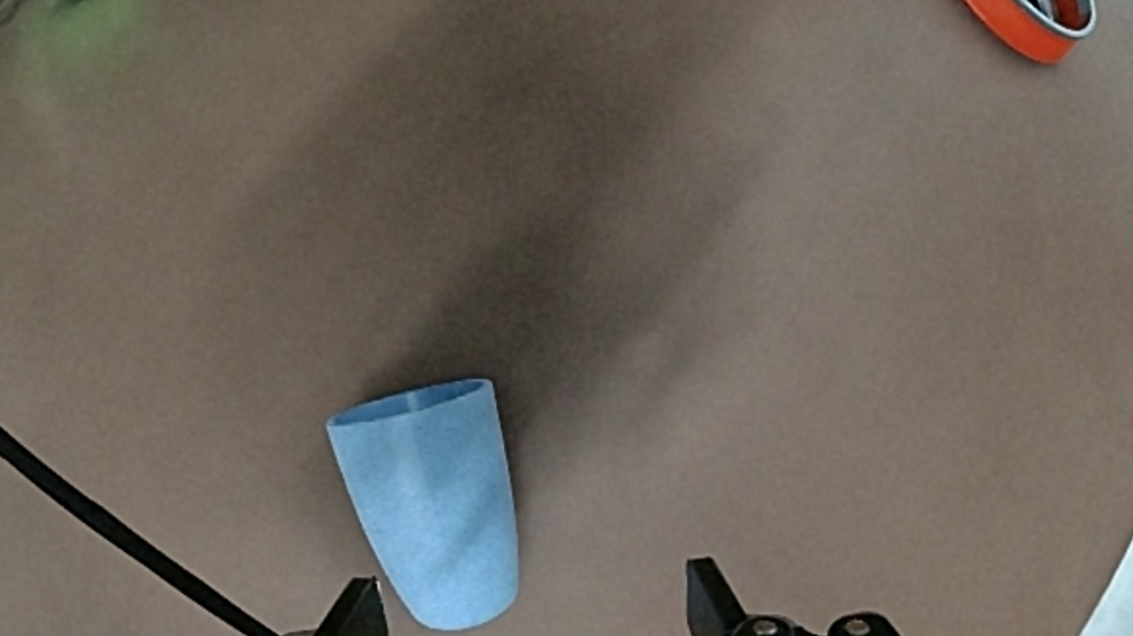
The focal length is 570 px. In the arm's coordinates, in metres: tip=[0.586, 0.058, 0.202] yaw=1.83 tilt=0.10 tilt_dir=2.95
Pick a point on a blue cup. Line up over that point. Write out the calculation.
Blue cup: pixel (466, 526)
Going straight down, the gripper lands at: (537, 485)
Error right in the image ≈ -0.030 m
Error up in the image ≈ 0.001 m
Image right, in the arm's axes = (cos(yaw), sin(yaw)) = (cos(1.83), sin(1.83)) = (-0.256, 0.967)
Image up, in the arm's axes = (-sin(yaw), cos(yaw)) = (-0.967, -0.256)
Move = error right * image right + error up * image up = -0.030 * (-0.256, 0.967) + 0.001 * (-0.967, -0.256) = (0.007, -0.029) m
Goal = tip + move = (0.586, 0.058) + (0.007, -0.029) = (0.593, 0.029) m
Length of the move = sqrt(0.007^2 + (-0.029)^2) = 0.030 m
Lined up to begin with (within 0.02 m)? 0.030 >= 0.02, so no
